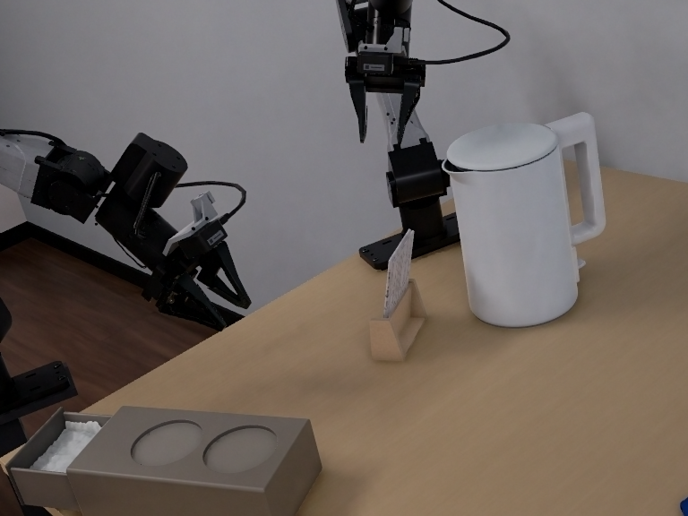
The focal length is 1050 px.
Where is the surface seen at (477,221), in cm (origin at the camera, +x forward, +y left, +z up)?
(127.8, -16.4, 4.4)

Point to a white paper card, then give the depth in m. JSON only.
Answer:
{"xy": [395, 289], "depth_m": 1.310}

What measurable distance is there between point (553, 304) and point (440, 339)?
15.0 cm

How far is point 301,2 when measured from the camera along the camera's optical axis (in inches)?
84.25

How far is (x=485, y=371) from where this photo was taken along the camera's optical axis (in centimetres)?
125.9

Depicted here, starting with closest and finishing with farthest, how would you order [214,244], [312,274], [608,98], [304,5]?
1. [214,244]
2. [608,98]
3. [304,5]
4. [312,274]

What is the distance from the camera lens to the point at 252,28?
230.9 cm

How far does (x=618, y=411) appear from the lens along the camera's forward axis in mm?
1140

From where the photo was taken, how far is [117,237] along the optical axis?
4.099ft

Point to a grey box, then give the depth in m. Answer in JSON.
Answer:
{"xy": [118, 481], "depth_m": 1.101}

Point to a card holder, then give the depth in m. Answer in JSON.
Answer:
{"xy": [393, 332], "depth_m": 1.297}

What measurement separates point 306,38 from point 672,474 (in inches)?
54.61

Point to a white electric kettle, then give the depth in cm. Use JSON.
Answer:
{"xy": [518, 277], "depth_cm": 129.3}

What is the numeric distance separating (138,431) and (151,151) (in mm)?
319

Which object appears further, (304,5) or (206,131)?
(206,131)

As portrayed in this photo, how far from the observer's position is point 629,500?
3.330 feet

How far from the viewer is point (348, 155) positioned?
225.3cm

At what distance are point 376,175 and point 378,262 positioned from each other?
0.70 meters

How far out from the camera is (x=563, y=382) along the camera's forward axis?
120.8cm

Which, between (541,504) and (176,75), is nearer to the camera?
(541,504)

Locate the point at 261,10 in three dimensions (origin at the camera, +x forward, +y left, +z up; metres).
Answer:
(2.255, 0.179, 0.534)
